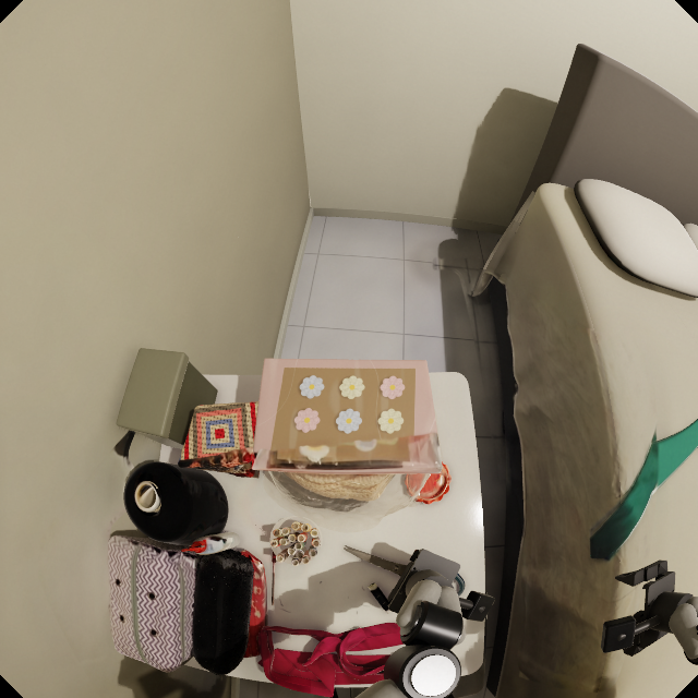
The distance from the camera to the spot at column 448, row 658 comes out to 20.0 cm.
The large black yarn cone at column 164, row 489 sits 37.0 cm from the camera.
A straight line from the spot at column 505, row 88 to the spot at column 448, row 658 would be 178.7 cm long.
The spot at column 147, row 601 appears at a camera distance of 31.8 cm.
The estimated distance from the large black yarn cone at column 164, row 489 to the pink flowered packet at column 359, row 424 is 28.9 cm.
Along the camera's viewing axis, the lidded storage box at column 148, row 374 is 44.7 cm out.
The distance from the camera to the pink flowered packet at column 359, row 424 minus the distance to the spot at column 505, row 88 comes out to -59.0 cm.
